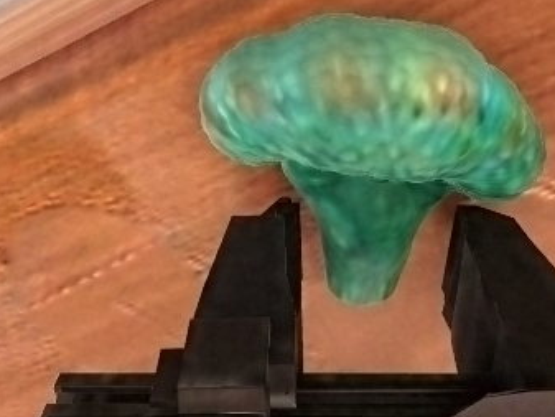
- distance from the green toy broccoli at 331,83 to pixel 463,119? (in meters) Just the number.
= 0.021
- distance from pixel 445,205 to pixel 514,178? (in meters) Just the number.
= 0.035
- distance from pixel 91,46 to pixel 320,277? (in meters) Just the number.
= 0.067
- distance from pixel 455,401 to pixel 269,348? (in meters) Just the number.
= 0.029
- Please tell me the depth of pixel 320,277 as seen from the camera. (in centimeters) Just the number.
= 17.8
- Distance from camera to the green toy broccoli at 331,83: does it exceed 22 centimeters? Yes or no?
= no
